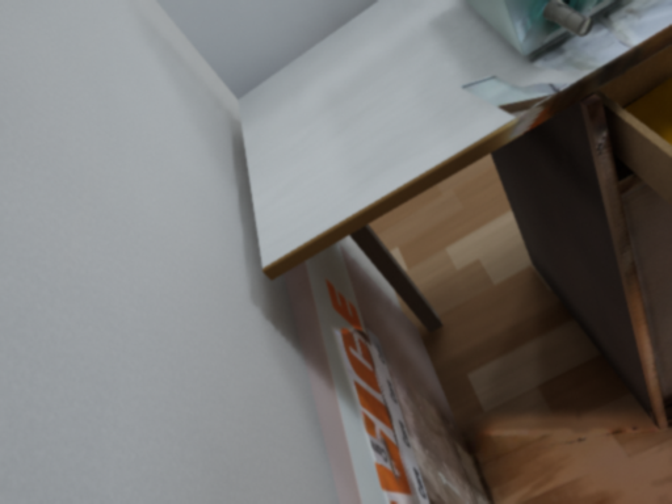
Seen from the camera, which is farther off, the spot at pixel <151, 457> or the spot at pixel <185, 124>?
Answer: spot at pixel <185, 124>
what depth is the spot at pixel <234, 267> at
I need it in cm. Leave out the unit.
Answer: 67.5
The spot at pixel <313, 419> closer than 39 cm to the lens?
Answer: No.
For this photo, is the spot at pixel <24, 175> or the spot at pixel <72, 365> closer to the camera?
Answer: spot at pixel <72, 365>
